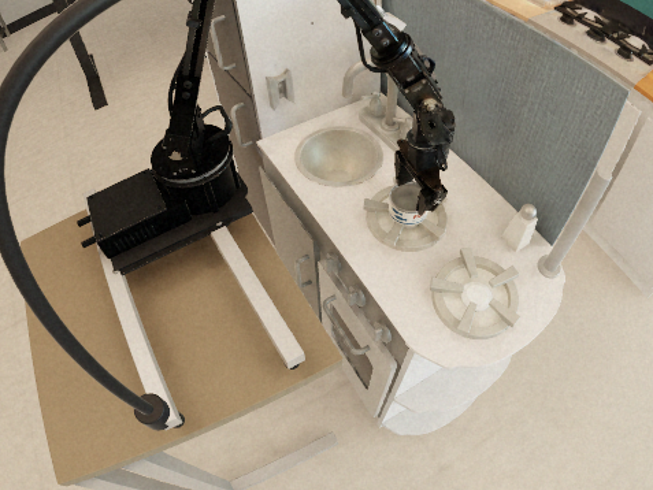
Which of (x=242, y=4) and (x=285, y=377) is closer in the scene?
(x=285, y=377)

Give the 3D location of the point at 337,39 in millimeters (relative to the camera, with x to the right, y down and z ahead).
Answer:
(29, -375, 730)

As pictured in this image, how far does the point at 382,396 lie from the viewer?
76.6 cm

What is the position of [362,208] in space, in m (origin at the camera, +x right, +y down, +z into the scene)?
(0.058, -0.058, 0.697)

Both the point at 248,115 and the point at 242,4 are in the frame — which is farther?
the point at 248,115

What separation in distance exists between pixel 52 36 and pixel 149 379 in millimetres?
347

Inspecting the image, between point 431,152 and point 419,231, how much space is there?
6.77 inches

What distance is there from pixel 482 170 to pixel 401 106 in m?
0.232

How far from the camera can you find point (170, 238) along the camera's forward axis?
496mm

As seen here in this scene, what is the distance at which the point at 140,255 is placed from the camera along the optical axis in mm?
483

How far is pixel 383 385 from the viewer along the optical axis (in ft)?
2.352

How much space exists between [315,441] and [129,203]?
27.31 inches

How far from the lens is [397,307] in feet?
1.937

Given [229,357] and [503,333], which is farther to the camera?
[503,333]

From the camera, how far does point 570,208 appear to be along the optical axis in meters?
0.570

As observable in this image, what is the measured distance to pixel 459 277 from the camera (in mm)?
613

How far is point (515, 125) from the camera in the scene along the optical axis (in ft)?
1.962
